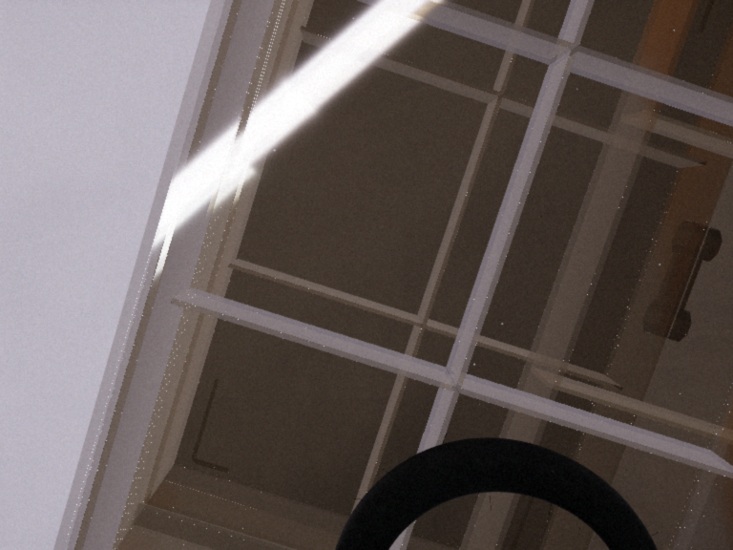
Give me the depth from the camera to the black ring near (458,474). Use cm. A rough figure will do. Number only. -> 9
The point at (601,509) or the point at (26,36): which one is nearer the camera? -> point at (601,509)
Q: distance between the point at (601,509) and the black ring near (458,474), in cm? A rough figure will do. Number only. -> 2
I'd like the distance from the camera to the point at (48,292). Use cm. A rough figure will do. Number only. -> 22
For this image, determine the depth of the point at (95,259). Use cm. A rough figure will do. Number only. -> 22
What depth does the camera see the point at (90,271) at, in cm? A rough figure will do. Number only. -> 22
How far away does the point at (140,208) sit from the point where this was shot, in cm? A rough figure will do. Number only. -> 22
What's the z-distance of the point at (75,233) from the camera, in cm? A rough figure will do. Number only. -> 22
